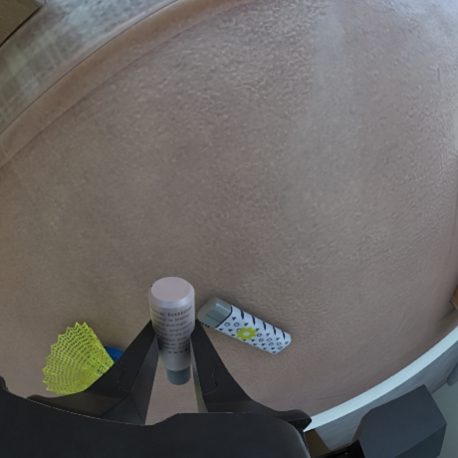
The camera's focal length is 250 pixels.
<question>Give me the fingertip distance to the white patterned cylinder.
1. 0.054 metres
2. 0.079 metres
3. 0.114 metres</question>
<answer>2</answer>
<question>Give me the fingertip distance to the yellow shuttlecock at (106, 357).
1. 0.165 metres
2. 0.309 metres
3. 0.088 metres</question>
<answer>3</answer>
